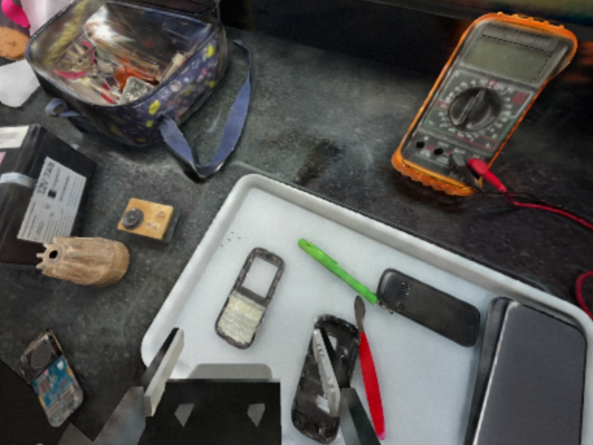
[request] For this image, determine the depth of the black battery seen at (27, 180). Answer in a sentence.
[reply] The range from the camera to the black battery seen at (27, 180) is 22.2 cm.
[request] Please determine whether the point at (334, 97) is closer to the camera than the dark smartphone seen at (515, 441).
[reply] no
[request] Tell me the distance between the camera and the black phone back cover seen at (450, 319). Answer in a sentence.
[reply] In camera coordinates, the black phone back cover seen at (450, 319) has a depth of 28.5 cm.
[request] which one closer to camera, the point at (225, 375) or the point at (326, 157)? Answer in a sentence.
[reply] Measured from the camera, the closer of the point at (225, 375) and the point at (326, 157) is the point at (225, 375).
[request] which is deeper the point at (264, 25) or the orange multimeter seen at (517, 73)
Answer in a sentence.
[reply] Between the point at (264, 25) and the orange multimeter seen at (517, 73), the greater distance from the camera belongs to the point at (264, 25).
[request] Estimate how far the dark smartphone seen at (515, 441) lies from the black phone back cover seen at (450, 319) in the physical scene. Answer in a sentence.
[reply] The segment joining the black phone back cover seen at (450, 319) and the dark smartphone seen at (515, 441) has a length of 8.9 cm.
